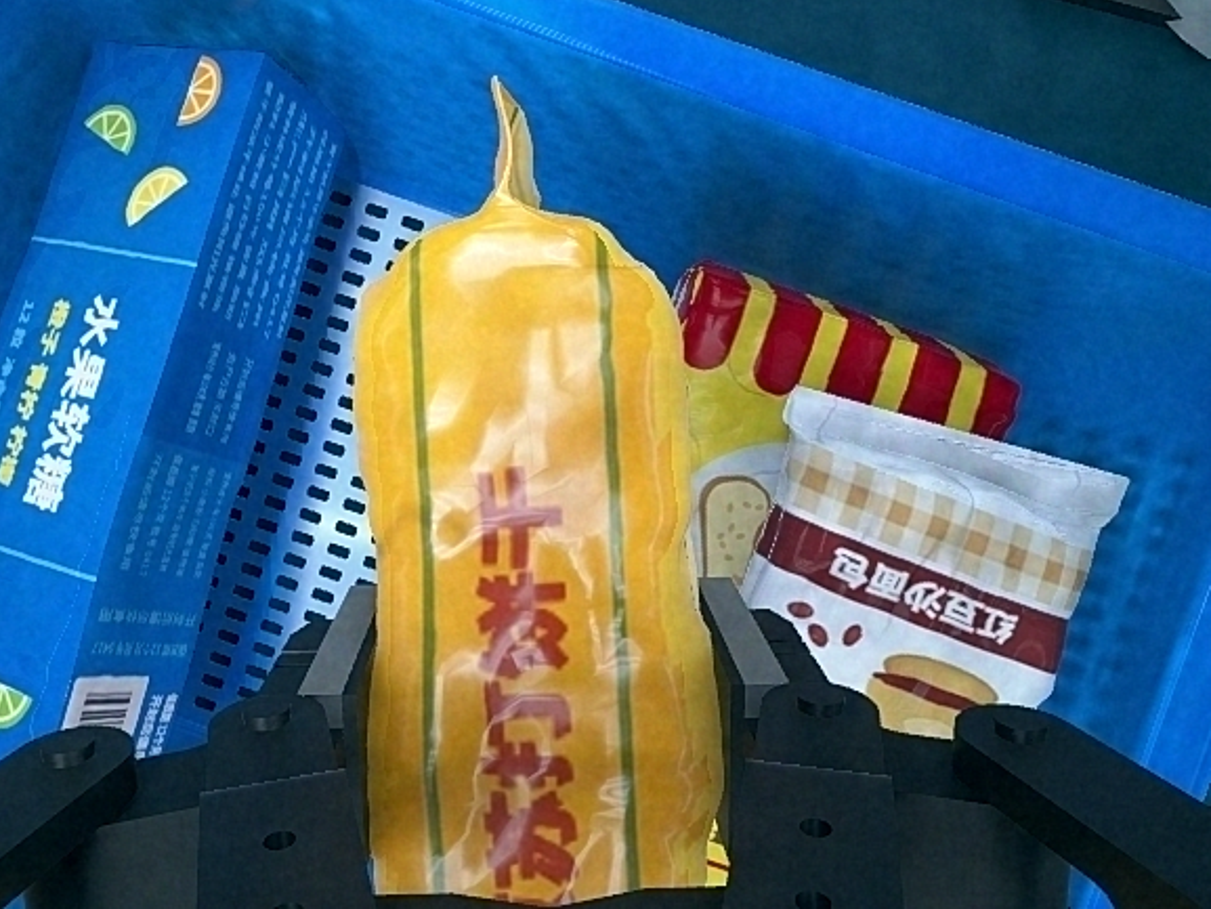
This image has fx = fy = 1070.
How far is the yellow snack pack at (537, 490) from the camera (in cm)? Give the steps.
Physical span ≈ 3.9 cm
Endpoints: (367, 497), (692, 484)
Span in pixels = sqrt((692 - 367)^2 + (497 - 484)^2) = 325 px
Distance from the camera = focal length * physical span / span in pixels = 1070 * 3.9 / 325 = 12.8 cm
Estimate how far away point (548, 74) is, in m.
0.248
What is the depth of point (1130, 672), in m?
0.246
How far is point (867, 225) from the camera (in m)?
0.264
